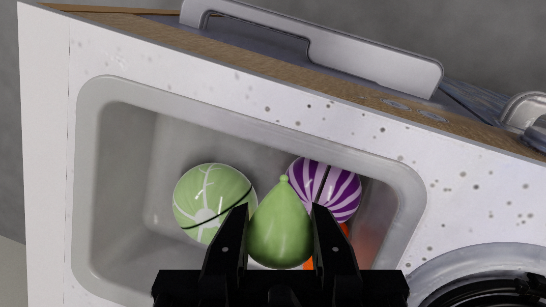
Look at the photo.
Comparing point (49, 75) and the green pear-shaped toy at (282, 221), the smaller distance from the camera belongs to the green pear-shaped toy at (282, 221).
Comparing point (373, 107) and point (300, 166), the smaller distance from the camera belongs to point (373, 107).
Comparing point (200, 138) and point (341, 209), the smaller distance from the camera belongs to point (341, 209).
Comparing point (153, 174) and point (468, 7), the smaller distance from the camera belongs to point (153, 174).
